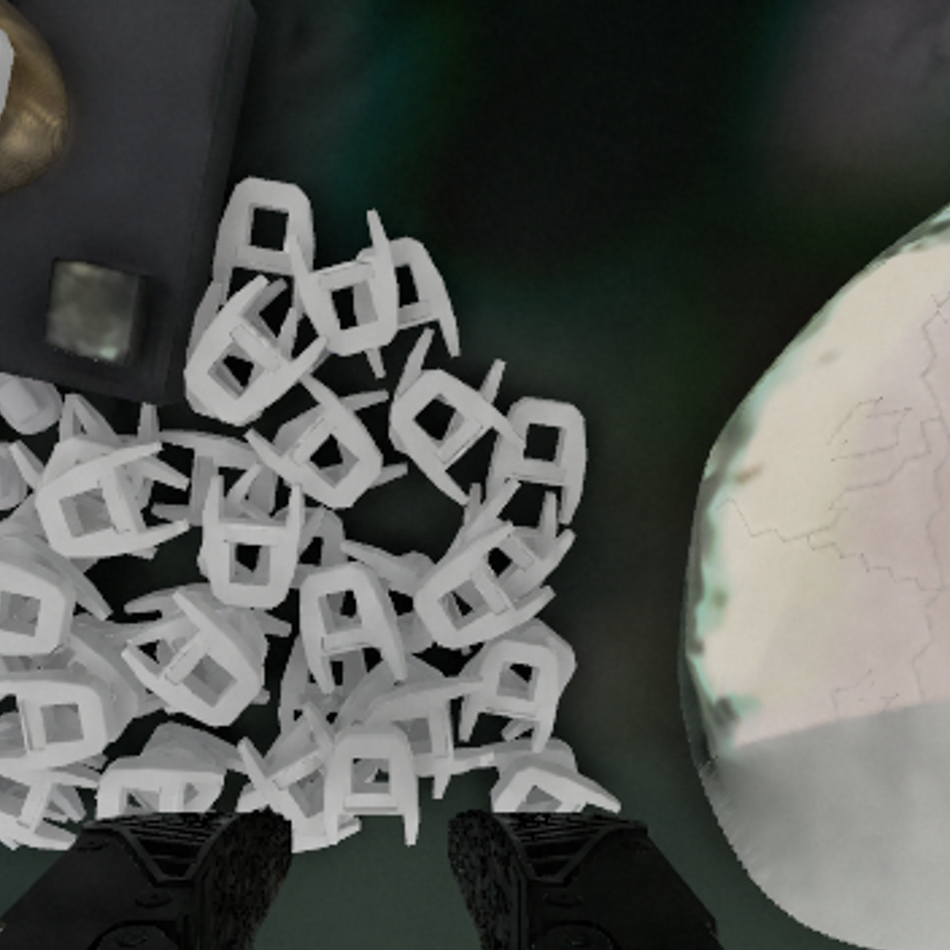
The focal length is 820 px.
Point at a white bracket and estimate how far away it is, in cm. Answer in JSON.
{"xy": [406, 792], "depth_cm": 19.3}
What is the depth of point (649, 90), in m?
0.191
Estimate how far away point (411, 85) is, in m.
0.191
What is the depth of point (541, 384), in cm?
20.4
